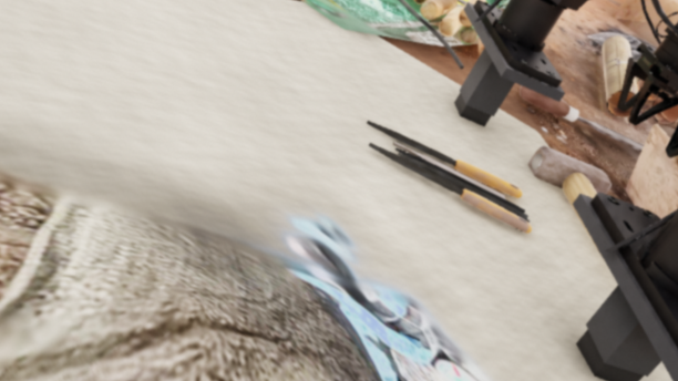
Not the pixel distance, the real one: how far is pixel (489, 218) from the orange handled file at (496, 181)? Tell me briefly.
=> Between pixel (489, 218) and the orange handled file at (496, 181), the distance is 0.078 m.
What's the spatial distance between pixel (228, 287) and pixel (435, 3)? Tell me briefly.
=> A string stretched from pixel (228, 287) to pixel (435, 3) would measure 0.959 m.
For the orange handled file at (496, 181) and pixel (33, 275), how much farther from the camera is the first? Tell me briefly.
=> Depth-wise, the orange handled file at (496, 181) exceeds pixel (33, 275) by 0.526 m.
